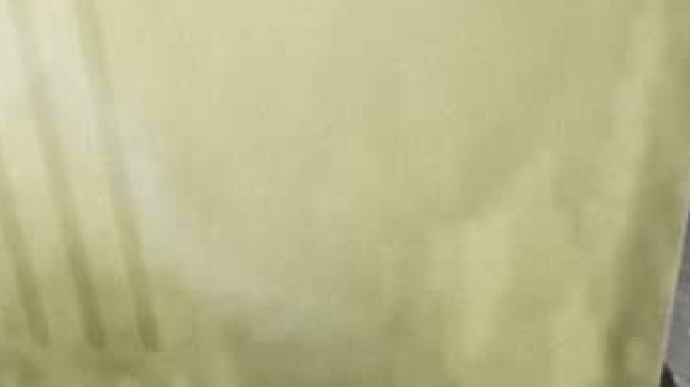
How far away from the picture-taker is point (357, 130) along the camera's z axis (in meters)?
0.06

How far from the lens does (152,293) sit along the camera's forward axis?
68 millimetres

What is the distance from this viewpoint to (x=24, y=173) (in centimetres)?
6.5

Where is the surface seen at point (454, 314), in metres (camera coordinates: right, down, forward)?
(0.010, 0.011, 0.069)

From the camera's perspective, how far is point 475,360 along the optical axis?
0.232 ft

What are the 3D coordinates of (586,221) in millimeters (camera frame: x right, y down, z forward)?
(22, 3, 67)

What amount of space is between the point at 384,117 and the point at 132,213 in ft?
0.08

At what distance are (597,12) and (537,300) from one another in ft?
0.09

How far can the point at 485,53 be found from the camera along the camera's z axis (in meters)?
0.06

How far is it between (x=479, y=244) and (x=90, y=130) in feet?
0.12

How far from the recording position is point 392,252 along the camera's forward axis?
0.218 ft

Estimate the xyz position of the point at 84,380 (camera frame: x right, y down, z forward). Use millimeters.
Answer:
(-25, 18, 74)

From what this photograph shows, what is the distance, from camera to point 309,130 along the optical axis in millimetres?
63

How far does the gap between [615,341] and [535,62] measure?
3.0 cm

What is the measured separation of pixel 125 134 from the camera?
63 mm

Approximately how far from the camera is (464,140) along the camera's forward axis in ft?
0.21

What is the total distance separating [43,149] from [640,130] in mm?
52
